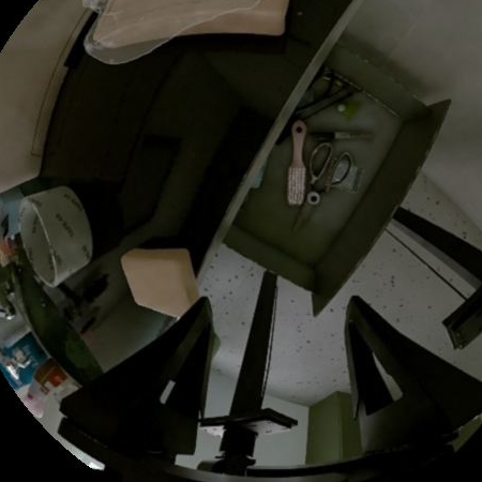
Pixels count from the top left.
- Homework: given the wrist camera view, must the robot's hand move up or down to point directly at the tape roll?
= up
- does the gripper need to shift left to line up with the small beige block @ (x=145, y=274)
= yes
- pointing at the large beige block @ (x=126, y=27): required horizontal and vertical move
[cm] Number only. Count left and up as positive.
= 8.9, 14.9
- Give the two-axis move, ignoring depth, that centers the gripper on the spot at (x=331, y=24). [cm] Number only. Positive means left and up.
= -3.2, 14.4
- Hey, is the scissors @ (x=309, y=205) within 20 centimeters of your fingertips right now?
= no
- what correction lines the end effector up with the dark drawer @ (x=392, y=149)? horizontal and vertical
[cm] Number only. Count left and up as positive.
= -23.1, 2.6
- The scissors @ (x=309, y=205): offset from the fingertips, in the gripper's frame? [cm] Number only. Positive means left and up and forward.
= -6.7, -9.0, 30.3
